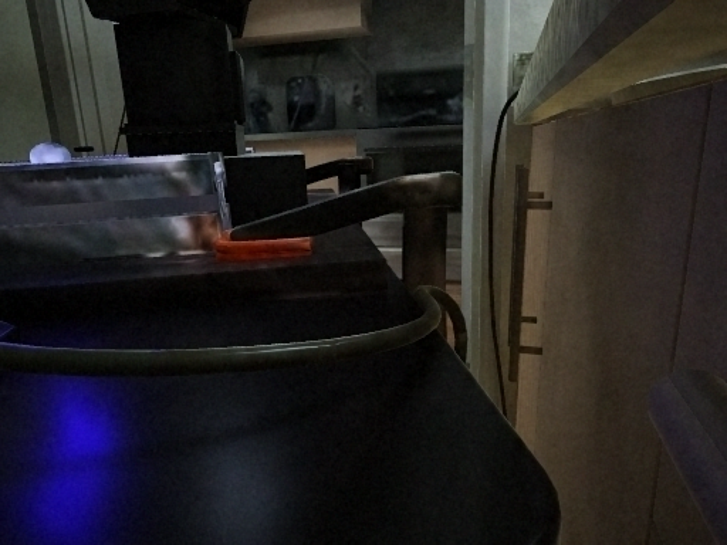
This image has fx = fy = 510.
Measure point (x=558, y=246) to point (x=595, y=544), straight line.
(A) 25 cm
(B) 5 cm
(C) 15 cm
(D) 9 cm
A
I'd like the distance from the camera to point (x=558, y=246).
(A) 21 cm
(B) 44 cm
B
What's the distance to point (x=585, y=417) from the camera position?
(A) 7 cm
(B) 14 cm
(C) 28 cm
C
